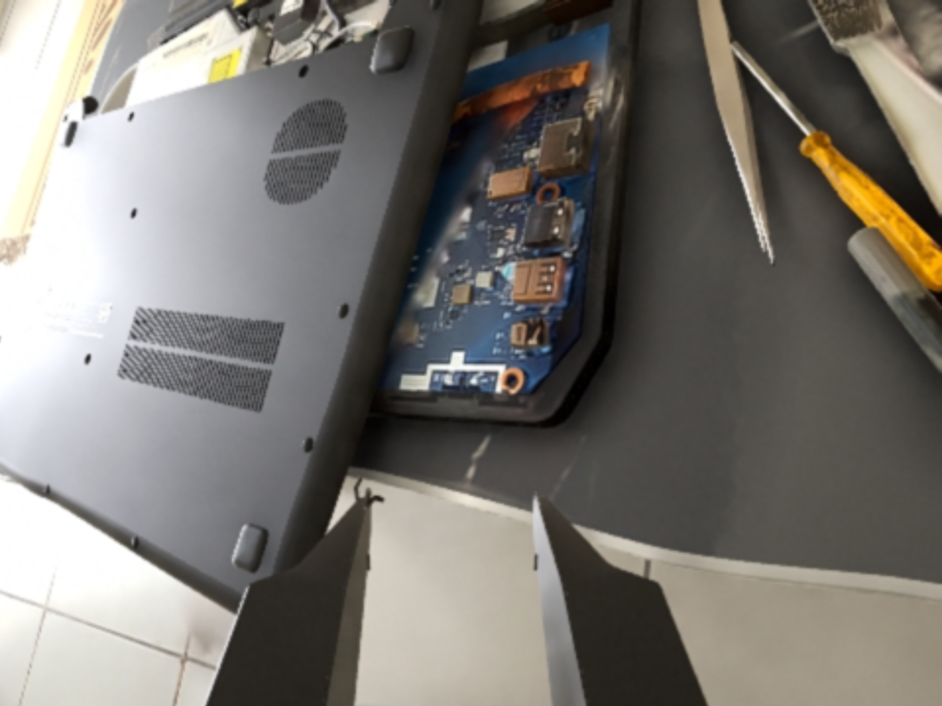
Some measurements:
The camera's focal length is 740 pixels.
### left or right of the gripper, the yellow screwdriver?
Right

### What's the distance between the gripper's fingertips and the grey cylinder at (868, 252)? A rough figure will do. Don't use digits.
Twelve centimetres

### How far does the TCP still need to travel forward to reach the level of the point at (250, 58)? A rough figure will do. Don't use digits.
Thirty-one centimetres

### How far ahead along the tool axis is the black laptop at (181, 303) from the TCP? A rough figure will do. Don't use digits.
Twenty-two centimetres

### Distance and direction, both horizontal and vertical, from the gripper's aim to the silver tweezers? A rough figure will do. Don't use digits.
Eight centimetres right and eight centimetres up

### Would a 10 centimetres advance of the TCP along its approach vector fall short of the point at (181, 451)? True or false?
True

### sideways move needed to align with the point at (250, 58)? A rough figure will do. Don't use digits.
Ten centimetres left

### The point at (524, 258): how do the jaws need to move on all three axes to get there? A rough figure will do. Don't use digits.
Three centimetres right, two centimetres up and thirteen centimetres forward

